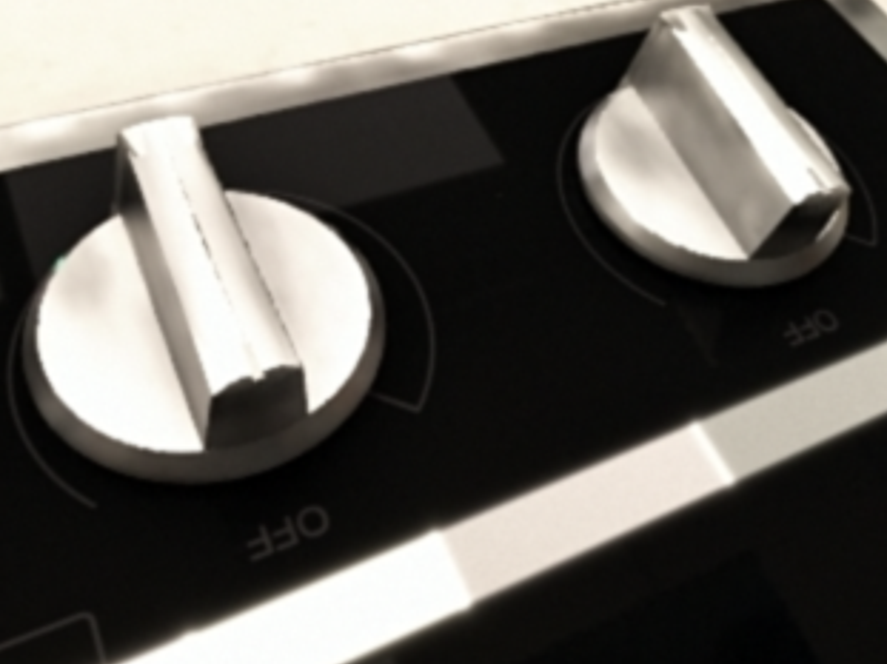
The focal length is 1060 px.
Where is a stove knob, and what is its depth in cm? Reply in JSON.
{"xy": [215, 317], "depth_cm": 10.9}
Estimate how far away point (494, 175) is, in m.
0.16
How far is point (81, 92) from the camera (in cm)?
16.1
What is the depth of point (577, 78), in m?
0.17
